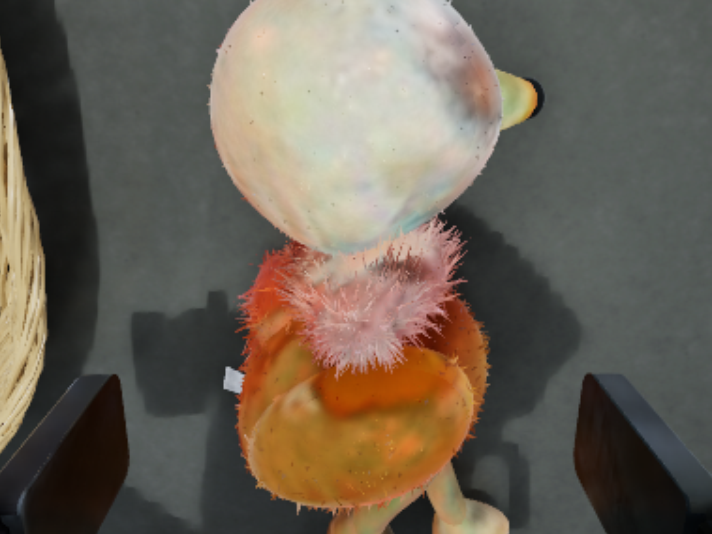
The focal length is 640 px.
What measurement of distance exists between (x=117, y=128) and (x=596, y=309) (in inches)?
7.79

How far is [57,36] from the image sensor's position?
0.727ft

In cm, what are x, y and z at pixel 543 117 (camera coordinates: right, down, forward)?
(6.9, -5.5, 23.4)

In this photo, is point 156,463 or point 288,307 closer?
point 288,307

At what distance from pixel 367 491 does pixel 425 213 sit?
0.284 feet

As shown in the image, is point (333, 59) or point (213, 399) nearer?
point (333, 59)

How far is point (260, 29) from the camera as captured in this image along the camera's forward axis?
166mm

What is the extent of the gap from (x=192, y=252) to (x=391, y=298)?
106 millimetres

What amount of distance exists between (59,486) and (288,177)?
0.326 feet

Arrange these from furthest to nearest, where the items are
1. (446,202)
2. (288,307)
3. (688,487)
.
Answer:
(288,307)
(446,202)
(688,487)

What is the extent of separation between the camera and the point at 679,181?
242 millimetres

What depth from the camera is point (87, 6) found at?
219 mm

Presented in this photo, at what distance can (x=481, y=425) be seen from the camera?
0.274 m

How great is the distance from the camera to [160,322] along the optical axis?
256 mm

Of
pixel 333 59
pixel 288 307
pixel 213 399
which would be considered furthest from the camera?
pixel 213 399

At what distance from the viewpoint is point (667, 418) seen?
0.274 metres

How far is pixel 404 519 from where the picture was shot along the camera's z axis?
288 mm

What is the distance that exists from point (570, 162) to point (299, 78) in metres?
0.124

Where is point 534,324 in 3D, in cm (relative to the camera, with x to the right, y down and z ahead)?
(7.2, 2.3, 25.9)

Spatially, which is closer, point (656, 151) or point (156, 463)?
point (656, 151)

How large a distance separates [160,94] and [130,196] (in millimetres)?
40

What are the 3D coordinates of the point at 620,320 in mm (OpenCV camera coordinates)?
(107, 22, 260)

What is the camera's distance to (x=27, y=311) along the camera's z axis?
0.197m
